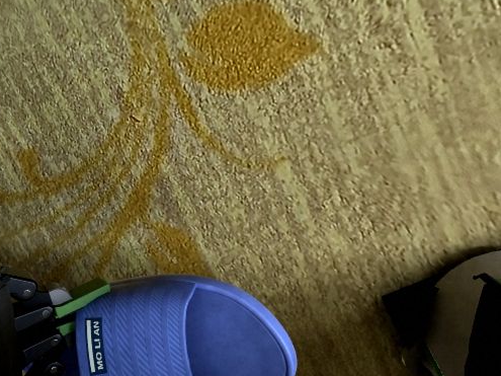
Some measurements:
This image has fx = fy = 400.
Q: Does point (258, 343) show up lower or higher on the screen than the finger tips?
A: Lower.
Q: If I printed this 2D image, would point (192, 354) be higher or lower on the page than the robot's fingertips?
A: Lower.
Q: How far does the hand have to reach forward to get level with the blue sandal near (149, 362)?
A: Approximately 140mm.
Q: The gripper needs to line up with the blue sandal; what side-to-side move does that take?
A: Left: 53mm.
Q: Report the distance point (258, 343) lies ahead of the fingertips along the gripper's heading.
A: Approximately 152mm.
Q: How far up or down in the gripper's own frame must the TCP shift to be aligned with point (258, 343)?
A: Down: 124mm.
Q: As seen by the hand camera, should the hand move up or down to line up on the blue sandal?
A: Down.
